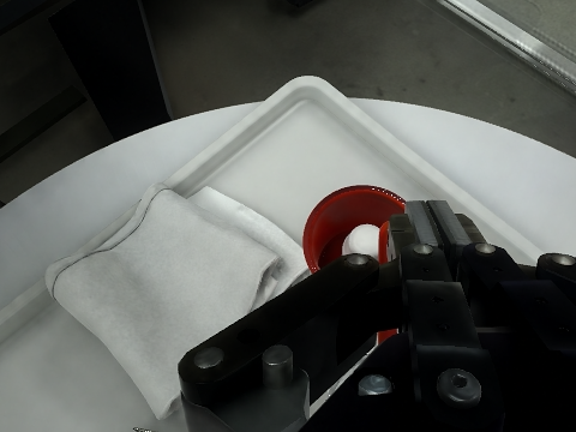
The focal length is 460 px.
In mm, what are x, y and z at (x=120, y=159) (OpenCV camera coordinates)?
(-176, -60, 500)

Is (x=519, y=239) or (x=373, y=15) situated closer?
(x=519, y=239)

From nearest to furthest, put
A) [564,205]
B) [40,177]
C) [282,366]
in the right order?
[282,366] < [564,205] < [40,177]

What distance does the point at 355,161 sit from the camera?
0.459 metres

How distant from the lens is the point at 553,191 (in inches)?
16.99

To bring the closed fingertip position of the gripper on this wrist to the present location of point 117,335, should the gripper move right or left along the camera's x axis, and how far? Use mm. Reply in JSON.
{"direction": "left", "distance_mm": 176}

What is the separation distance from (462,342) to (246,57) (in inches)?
60.92

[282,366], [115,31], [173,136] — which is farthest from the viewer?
[115,31]

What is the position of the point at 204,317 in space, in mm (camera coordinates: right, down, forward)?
(-68, 84, 385)

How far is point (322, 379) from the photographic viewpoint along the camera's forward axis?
11.0 cm

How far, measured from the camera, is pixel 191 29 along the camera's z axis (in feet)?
5.235

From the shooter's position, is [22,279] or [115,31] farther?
[115,31]

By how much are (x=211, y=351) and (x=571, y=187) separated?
453mm

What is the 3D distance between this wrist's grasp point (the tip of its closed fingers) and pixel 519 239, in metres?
0.265

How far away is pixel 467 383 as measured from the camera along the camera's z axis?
0.220 feet

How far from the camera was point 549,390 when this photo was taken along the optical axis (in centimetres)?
7.8

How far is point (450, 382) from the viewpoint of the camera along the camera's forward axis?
0.067m

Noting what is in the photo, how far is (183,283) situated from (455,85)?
1.249 meters

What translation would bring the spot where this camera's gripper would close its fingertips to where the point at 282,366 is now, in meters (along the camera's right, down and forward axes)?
(-0.051, 0.025, -0.080)

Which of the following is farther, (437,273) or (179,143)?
(179,143)

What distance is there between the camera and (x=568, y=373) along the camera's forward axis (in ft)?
0.237

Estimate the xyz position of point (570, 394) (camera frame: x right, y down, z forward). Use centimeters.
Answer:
(4.6, 2.9, 7.2)

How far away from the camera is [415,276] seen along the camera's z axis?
0.111 m

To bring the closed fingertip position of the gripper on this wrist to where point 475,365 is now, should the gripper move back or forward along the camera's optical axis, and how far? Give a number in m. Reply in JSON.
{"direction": "back", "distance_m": 0.094}

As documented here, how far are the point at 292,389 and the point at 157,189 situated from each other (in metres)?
0.362

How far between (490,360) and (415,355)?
12mm
